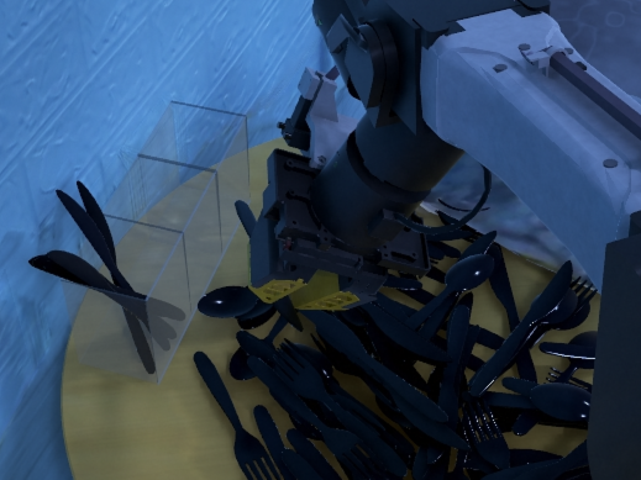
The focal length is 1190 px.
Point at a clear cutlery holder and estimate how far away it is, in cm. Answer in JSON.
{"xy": [172, 253], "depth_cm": 90.4}
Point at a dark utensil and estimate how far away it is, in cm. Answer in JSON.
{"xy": [263, 352], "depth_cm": 93.3}
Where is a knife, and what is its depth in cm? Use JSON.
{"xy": [430, 425], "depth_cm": 86.8}
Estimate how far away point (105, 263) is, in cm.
92.1
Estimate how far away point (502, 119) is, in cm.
50.6
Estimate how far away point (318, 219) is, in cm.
69.7
